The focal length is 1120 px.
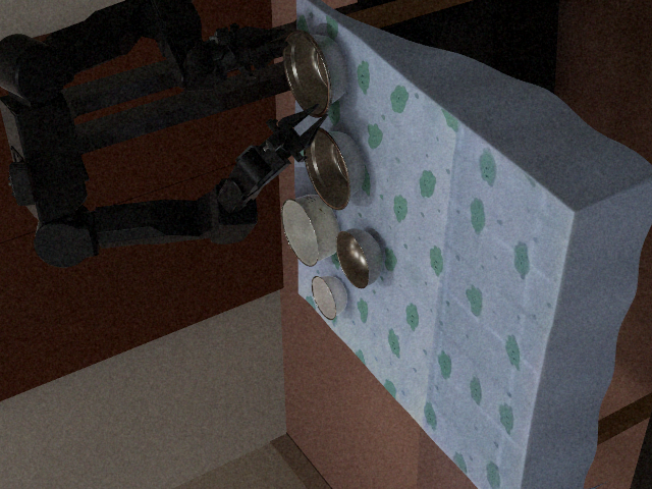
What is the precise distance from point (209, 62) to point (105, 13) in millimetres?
312

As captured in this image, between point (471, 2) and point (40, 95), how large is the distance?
3.517 ft

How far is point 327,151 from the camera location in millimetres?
2371

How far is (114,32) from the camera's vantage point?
2.37m

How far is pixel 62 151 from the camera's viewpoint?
7.758ft

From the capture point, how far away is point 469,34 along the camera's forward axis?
2.76 m

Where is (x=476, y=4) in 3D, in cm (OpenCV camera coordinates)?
(36.4, -58.1, 269.9)

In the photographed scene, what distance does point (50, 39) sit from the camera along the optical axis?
231.3 cm

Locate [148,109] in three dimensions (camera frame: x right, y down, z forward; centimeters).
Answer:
(-41.7, -31.7, 262.3)

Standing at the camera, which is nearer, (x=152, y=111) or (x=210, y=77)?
(x=210, y=77)

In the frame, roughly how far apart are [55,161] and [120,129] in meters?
0.24

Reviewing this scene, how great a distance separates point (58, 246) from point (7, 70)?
1.376ft

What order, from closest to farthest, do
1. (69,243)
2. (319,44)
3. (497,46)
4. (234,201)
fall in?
(319,44)
(234,201)
(69,243)
(497,46)

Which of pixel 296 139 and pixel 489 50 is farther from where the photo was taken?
pixel 489 50

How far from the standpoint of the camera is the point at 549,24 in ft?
9.09

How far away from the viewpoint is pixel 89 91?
2.50 metres

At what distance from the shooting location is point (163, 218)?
249.4 cm
